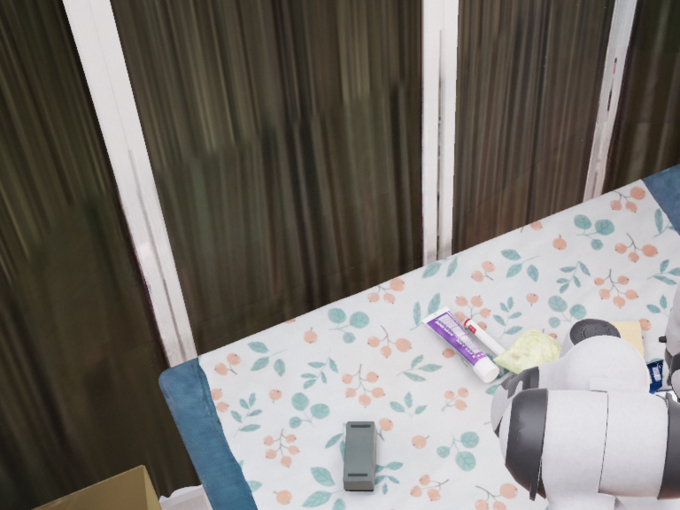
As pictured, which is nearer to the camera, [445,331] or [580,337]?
[580,337]

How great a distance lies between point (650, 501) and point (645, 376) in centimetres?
69.0

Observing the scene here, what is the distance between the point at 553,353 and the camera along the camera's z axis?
2.340 m

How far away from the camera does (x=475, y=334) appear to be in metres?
2.379

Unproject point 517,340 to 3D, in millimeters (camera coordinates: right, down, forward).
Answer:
(297, 143, 2336)

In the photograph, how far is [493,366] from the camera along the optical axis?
231.1 cm

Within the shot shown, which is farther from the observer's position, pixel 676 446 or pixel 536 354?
pixel 536 354

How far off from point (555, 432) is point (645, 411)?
0.326 feet

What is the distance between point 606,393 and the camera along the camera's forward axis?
1509mm

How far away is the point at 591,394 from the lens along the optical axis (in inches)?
59.12

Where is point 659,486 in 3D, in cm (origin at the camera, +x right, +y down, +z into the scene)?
(33.6, 24.4, 146.9)

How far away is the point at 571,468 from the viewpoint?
4.826ft

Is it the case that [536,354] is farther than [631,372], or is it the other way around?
[536,354]

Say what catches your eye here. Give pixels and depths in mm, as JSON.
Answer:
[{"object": "grey eraser", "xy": [365, 461], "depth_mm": 2212}]

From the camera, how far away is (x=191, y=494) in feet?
9.638

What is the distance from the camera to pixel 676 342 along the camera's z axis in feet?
6.736

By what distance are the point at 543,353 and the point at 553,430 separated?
0.863 m

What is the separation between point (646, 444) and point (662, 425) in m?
0.028
